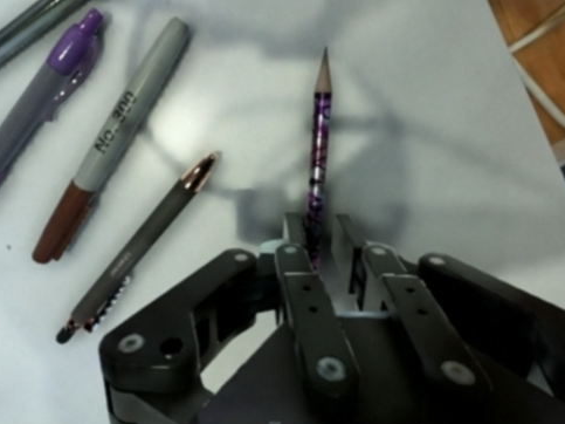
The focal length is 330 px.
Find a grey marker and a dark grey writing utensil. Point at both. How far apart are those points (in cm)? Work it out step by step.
Grey marker: at (62, 226), depth ≈ 16.0 cm
Dark grey writing utensil: at (180, 190), depth ≈ 15.4 cm
Difference in the image plane ≈ 6.1 cm
Depth difference = 16.0 − 15.4 = 0.6 cm
Straight-line distance = √(difference in the image plane² + depth difference²) = √(6.1² + 0.6²) = 6.1 cm
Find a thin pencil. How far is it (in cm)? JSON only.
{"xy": [318, 156], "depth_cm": 15.1}
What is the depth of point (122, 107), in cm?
14.2
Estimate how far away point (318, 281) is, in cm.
9.7
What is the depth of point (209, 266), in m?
0.112
